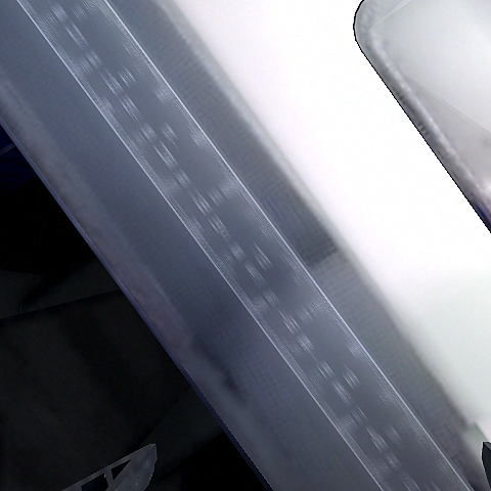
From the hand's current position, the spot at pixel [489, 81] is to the right.
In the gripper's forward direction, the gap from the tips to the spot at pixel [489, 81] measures 102 mm.
